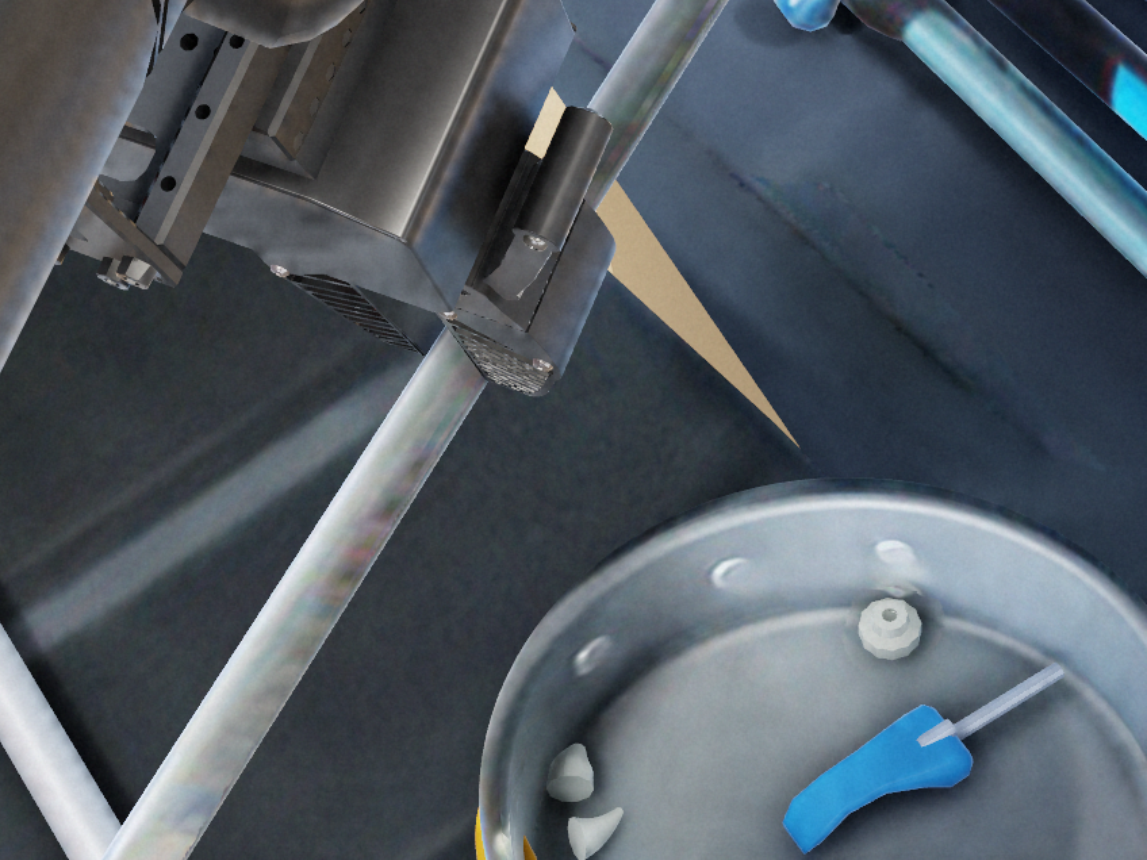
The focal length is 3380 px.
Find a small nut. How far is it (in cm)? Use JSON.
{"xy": [890, 617], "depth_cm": 80.0}
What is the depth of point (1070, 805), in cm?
77.0
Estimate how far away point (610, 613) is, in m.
0.78
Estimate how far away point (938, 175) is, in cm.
101.1
